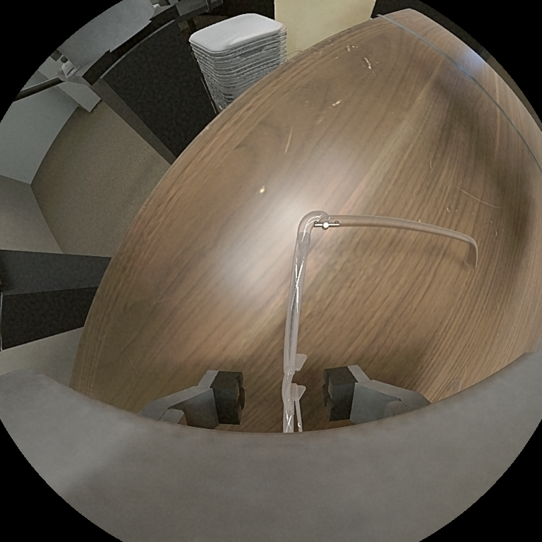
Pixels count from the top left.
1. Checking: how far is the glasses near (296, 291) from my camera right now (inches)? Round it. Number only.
3
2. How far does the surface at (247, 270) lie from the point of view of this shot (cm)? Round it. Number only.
12
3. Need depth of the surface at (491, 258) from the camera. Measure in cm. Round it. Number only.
11
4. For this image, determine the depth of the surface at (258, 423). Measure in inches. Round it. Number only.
5
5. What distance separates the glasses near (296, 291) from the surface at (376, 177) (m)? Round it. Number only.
0.10
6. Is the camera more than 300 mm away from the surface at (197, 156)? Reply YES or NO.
NO
